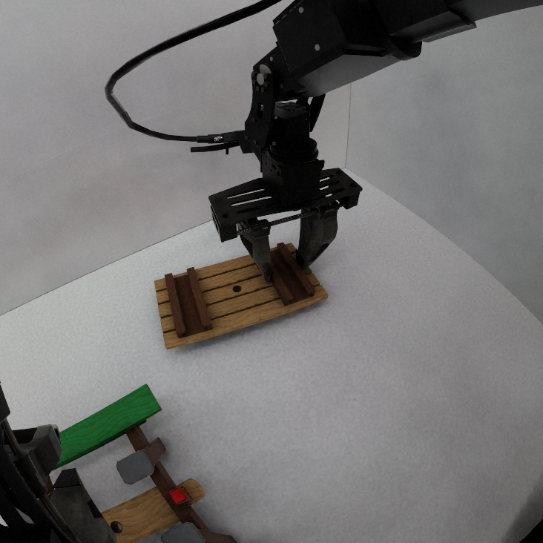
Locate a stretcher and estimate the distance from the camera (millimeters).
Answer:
(159, 513), 154 millimeters

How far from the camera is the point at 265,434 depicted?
246mm

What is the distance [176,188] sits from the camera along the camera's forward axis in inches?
14.87

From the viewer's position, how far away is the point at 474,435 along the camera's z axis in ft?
0.724

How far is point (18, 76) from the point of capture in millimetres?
157

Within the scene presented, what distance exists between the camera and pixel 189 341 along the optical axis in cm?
28.0

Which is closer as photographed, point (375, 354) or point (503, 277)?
point (375, 354)

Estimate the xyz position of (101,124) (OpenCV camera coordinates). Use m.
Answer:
(-0.197, -0.171, 0.258)

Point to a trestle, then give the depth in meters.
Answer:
(200, 538), 0.120 meters

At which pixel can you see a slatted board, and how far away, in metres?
[185, 319], 0.295 metres

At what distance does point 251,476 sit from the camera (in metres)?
0.218

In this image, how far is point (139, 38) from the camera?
0.696 feet

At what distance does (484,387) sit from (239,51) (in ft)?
1.691

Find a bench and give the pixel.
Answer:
(109,423)

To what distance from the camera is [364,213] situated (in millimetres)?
456

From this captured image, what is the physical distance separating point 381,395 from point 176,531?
22.7 cm

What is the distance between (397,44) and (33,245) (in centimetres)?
44.9

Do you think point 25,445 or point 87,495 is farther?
point 87,495

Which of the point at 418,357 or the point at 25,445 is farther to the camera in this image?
the point at 418,357

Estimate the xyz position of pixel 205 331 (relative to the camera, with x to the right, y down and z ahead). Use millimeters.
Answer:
(-68, 64, 288)

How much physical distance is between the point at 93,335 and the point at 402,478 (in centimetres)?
39.1
